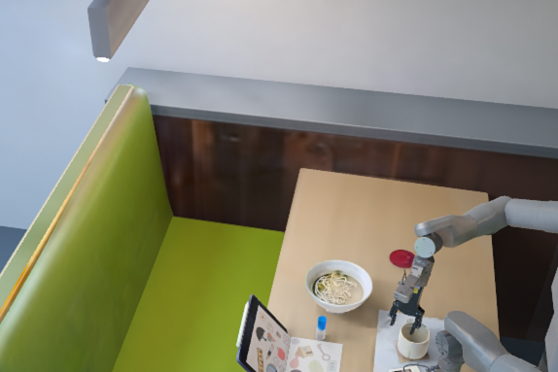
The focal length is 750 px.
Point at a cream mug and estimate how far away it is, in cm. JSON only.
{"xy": [407, 347], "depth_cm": 214.8}
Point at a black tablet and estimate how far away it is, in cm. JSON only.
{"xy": [240, 360], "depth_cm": 200.4}
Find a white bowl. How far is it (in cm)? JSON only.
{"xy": [330, 281], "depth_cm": 235.0}
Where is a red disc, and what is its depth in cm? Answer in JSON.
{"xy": [403, 260], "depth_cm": 252.7}
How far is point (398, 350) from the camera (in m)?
2.21
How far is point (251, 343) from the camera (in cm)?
207.8
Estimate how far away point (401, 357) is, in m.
2.19
